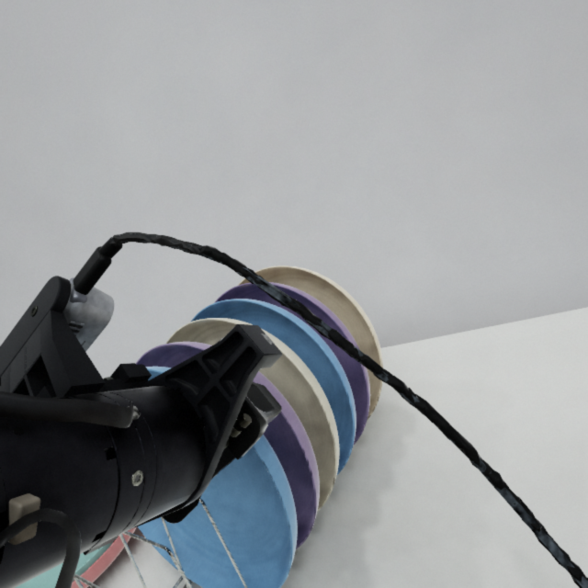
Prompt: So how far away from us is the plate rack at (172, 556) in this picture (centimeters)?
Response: Approximately 29.1 cm.

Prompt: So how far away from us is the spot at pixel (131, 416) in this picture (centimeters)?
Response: Approximately 16.4 cm.

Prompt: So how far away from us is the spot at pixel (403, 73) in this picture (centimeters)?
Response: Approximately 50.2 cm.

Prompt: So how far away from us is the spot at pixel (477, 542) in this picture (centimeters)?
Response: Approximately 32.7 cm.

